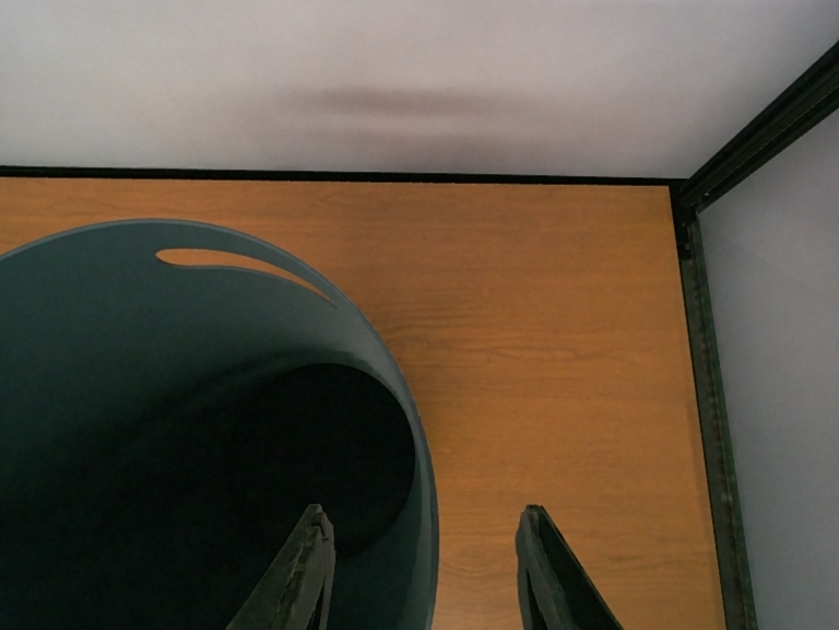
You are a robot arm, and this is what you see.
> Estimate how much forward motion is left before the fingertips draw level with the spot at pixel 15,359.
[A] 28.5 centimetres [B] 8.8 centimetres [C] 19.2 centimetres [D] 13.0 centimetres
[B]
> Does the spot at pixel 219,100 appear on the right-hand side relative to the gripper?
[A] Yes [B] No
[B]
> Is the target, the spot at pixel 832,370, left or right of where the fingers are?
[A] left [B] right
[B]
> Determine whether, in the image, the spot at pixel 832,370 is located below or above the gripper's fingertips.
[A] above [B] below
[A]
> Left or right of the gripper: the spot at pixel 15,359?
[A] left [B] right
[A]
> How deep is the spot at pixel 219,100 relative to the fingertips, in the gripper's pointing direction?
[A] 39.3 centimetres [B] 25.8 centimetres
[A]
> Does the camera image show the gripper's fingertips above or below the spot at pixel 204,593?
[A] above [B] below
[A]
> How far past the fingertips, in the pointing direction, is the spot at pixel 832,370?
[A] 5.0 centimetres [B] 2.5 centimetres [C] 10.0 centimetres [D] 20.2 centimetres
[D]
